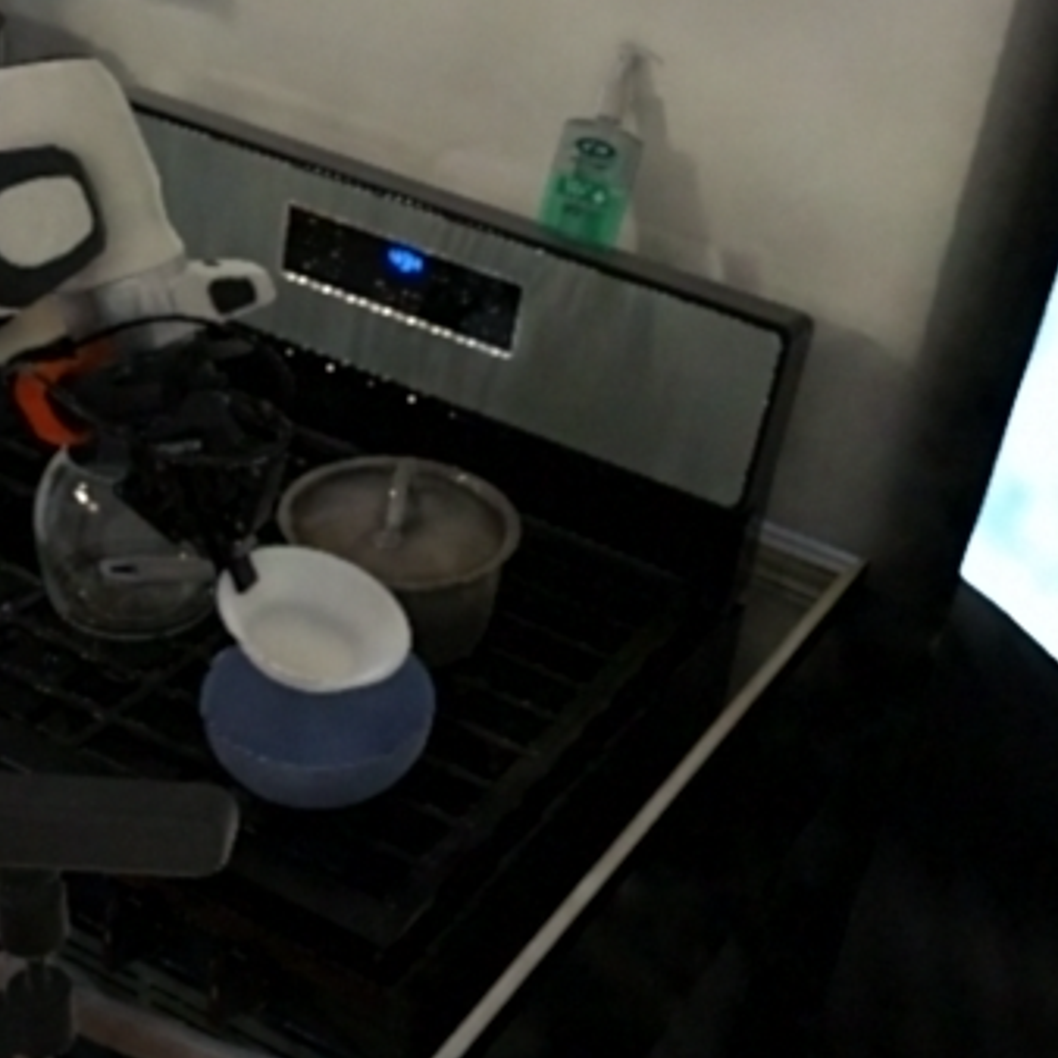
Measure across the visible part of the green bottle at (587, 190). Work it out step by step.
Real span ~ 11.2 cm
Opposite edges: (572, 240), (610, 116)
Span in the image = sqrt((610 - 572)**2 + (240 - 116)**2) = 130 px
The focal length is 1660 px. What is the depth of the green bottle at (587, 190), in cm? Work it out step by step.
Distance = focal length * real span / span in the image = 1660 * 11.2 / 130 = 143.0 cm
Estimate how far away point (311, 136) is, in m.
1.67
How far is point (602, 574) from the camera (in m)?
1.58
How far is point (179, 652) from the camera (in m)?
1.34
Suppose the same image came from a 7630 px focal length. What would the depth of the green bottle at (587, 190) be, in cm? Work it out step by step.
Distance = focal length * real span / span in the image = 7630 * 11.2 / 130 = 657.4 cm
